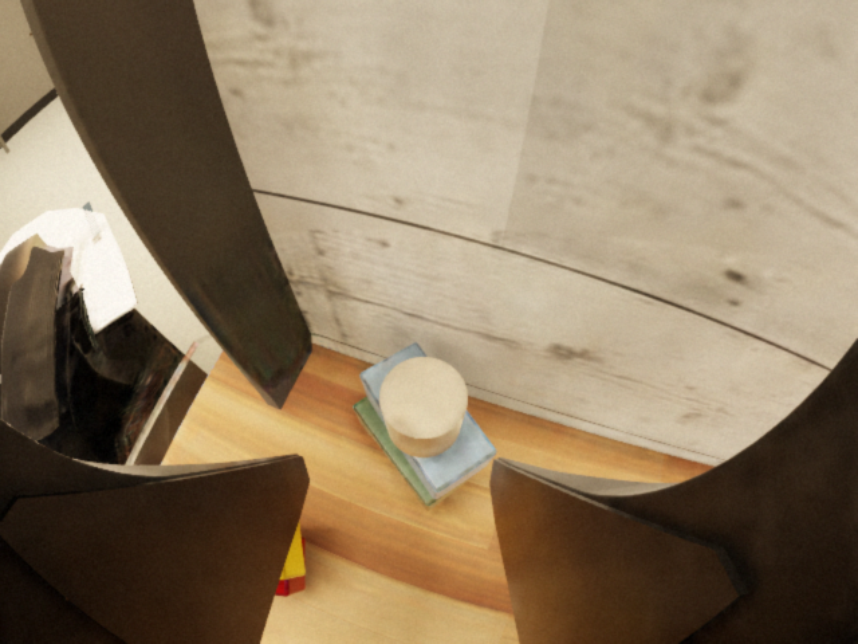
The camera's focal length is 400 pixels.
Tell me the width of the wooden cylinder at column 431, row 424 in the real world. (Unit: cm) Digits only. 2.8
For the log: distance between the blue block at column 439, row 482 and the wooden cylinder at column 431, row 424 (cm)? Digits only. 3.3
